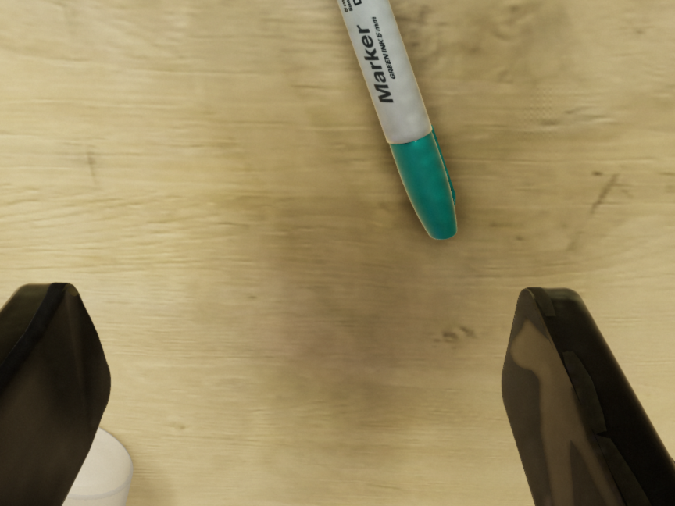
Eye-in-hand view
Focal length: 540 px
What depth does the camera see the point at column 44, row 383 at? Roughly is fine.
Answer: I'd estimate 7 centimeters.
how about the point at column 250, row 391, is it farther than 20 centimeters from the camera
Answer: yes
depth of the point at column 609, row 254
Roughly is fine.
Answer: Roughly 27 centimeters from the viewpoint.
